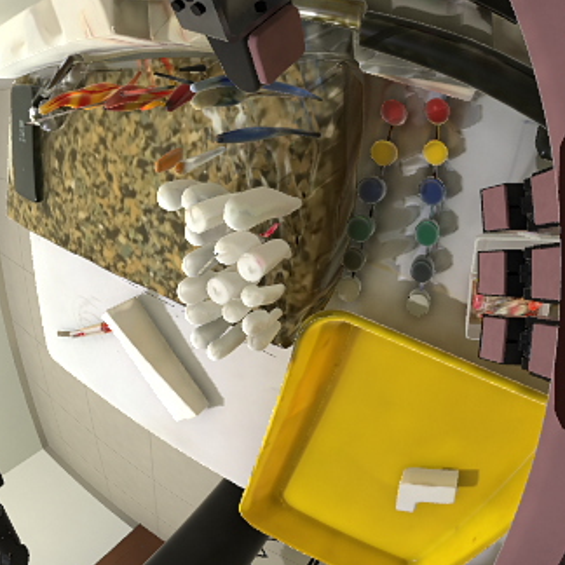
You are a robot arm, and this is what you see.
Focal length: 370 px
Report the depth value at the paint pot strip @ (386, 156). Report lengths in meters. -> 0.249 m
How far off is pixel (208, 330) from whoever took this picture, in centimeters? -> 26.6 cm
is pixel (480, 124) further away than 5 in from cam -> yes
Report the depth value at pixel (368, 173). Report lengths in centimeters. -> 27.8 cm
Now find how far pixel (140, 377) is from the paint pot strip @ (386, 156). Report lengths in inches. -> 17.7 in
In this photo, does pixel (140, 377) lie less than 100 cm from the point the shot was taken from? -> yes
